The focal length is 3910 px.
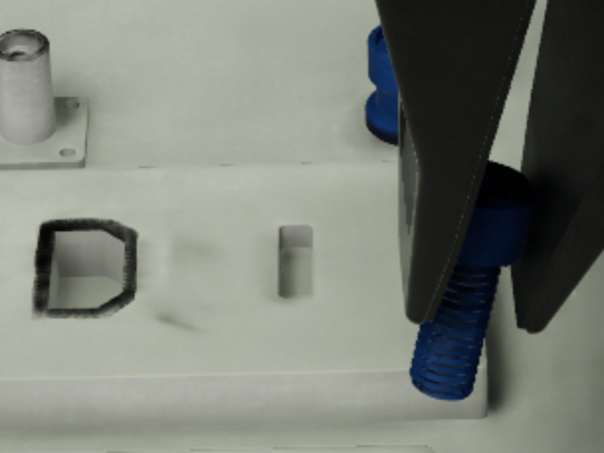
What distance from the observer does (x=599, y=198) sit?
0.439 meters

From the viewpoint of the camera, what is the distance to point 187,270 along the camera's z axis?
21.22 inches

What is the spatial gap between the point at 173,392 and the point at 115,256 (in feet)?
0.112

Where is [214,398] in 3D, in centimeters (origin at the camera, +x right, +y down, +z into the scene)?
(-1.2, 2.3, 52.2)

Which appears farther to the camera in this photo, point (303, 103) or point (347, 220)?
point (303, 103)

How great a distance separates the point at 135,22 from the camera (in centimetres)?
60.8

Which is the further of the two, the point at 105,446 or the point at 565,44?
the point at 105,446

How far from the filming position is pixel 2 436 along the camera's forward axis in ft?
1.720

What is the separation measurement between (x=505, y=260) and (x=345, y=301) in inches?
3.03

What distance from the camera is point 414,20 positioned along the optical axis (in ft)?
1.355

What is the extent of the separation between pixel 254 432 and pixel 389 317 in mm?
24

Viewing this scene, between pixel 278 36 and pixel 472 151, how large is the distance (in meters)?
0.175

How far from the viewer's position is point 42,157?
0.575 m

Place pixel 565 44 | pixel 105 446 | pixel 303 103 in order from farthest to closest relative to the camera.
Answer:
pixel 303 103
pixel 105 446
pixel 565 44

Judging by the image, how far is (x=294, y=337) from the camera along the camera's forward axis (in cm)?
52.6

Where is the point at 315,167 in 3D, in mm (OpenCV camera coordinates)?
(2, -8, 559)

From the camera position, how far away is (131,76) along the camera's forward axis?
1.953 ft

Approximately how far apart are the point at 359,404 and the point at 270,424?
1.2cm

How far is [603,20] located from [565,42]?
0.013m

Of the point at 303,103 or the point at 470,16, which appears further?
the point at 303,103

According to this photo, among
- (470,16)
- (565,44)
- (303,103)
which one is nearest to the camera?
(470,16)

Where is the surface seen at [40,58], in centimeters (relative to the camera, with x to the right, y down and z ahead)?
(-3.8, -2.5, 57.0)

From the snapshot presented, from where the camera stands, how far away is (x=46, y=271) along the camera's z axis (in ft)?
1.770
